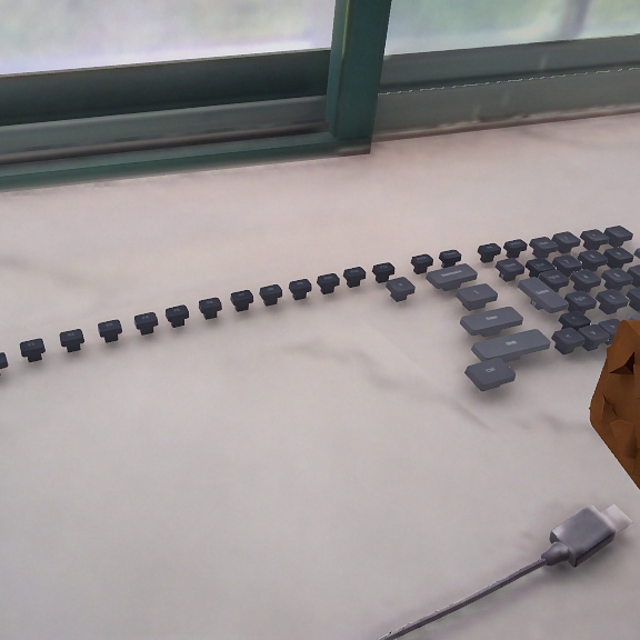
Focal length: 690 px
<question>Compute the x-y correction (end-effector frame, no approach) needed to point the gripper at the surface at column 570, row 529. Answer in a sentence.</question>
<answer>The planar move that aligns the end effector with the surface at column 570, row 529 is 16.2 cm right and 20.9 cm down.</answer>
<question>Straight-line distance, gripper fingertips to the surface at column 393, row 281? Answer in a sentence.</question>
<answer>The Euclidean distance from the gripper fingertips to the surface at column 393, row 281 is 43.3 cm.</answer>
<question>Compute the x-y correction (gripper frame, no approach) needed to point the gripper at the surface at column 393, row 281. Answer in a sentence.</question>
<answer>In the end effector's frame, pointing the fingers straight at the surface at column 393, row 281 calls for a shift of 11.5 cm right and 17.3 cm down.</answer>
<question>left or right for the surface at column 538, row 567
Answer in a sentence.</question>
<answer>From the hand's current position, the surface at column 538, row 567 is to the right.</answer>
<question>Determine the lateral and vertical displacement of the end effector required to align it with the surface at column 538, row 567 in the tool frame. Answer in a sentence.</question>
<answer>The alignment correction needed for the surface at column 538, row 567 in the gripper's own frame is 14.2 cm right and 21.6 cm down.</answer>
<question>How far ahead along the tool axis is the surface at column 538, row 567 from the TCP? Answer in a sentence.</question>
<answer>Along where the gripper points, the separation between its tips and the surface at column 538, row 567 is 16.6 cm.</answer>
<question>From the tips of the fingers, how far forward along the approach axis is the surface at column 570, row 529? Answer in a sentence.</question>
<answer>Along the gripper's pointing direction, the surface at column 570, row 529 lies ahead of the fingertips by 18.2 cm.</answer>
